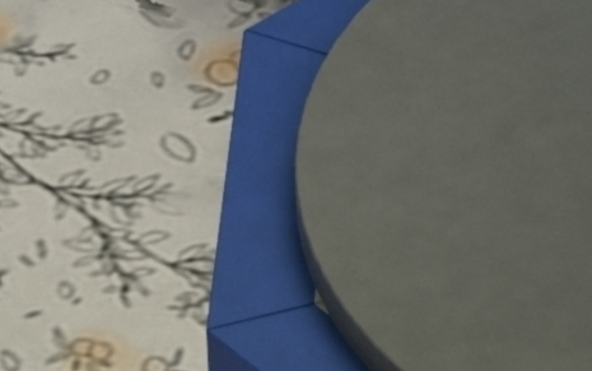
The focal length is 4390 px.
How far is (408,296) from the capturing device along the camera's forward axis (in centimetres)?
70.1

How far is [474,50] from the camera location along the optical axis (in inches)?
29.38

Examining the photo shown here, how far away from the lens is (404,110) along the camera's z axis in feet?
2.411

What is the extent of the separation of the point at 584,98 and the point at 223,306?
0.242ft

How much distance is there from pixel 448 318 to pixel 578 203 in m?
0.035

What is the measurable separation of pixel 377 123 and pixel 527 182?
2.9 centimetres

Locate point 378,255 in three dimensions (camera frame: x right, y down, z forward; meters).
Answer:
(0.013, 0.011, 0.708)

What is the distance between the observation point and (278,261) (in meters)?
0.718

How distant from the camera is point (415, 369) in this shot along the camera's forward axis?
68.8cm

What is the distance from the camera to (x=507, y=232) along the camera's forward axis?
71.1cm

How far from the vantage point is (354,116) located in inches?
28.90

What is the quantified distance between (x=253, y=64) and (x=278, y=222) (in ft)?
0.135

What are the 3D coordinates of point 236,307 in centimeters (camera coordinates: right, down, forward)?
(-1.0, 2.0, 71.0)

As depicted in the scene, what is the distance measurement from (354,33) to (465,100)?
0.026m

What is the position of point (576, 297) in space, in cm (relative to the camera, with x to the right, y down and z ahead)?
(4.5, 1.8, 69.9)

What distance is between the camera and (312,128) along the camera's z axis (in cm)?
73.2

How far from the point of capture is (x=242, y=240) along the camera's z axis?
2.368ft

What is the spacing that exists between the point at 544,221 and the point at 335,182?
3.5cm
